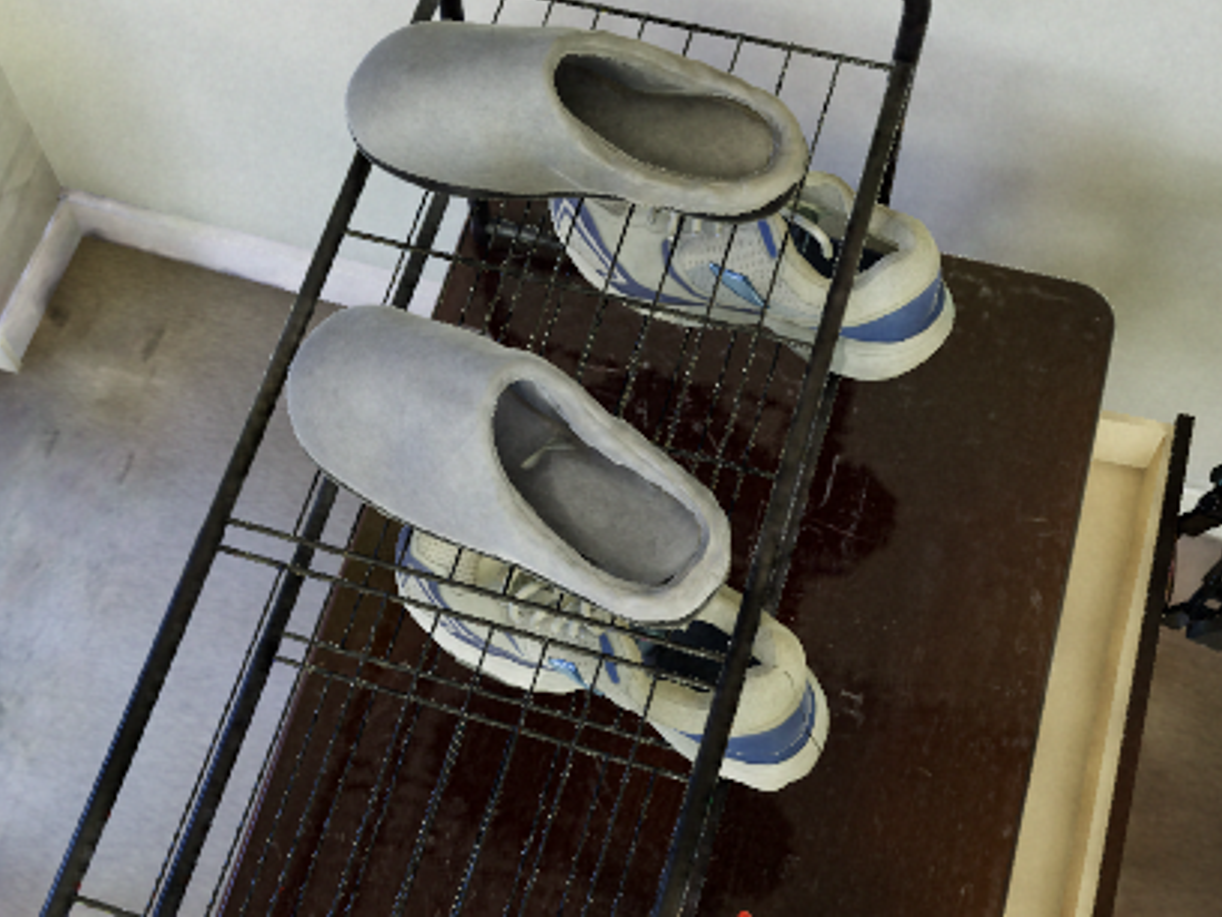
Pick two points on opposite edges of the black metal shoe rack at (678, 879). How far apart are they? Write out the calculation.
Real span: about 30.3 cm
Opposite edges: (264, 379), (799, 525)
Span in the image = sqrt((799 - 264)^2 + (525 - 379)^2) = 555 px
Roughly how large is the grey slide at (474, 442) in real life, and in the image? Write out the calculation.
Real span: about 25.0 cm
Opposite edges: (290, 363), (730, 552)
Span in the image = sqrt((730 - 290)^2 + (552 - 363)^2) = 479 px
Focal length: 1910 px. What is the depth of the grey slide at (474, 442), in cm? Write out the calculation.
Depth = focal length * real span / span in the image = 1910 * 25.0 / 479 = 99.7 cm
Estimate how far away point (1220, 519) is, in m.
1.374
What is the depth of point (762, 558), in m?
0.984
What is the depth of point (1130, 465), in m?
1.459
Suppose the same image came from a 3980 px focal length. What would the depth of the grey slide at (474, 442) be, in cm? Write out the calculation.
Depth = focal length * real span / span in the image = 3980 * 25.0 / 479 = 207.7 cm
